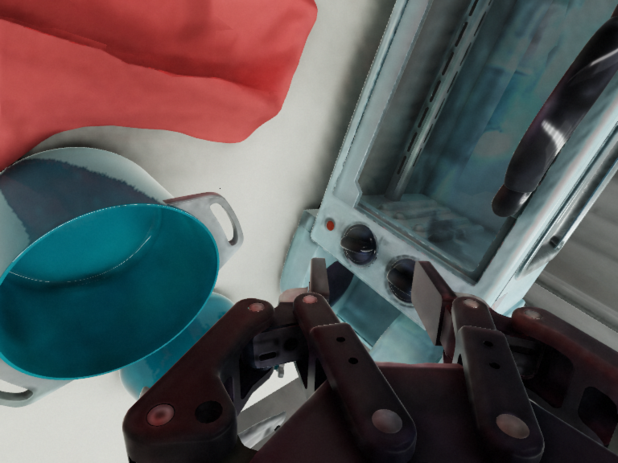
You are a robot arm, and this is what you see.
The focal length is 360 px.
TCP advance needed to reach pixel 35,448:
7.5cm
TCP advance needed to reach the teal pot located at 100,284:
7.8cm
TCP advance needed to reach pixel 236,288:
18.6cm
TCP advance needed to reach pixel 350,157:
17.0cm
the teal pot located at 100,284 side relative to gripper (left/right):
left
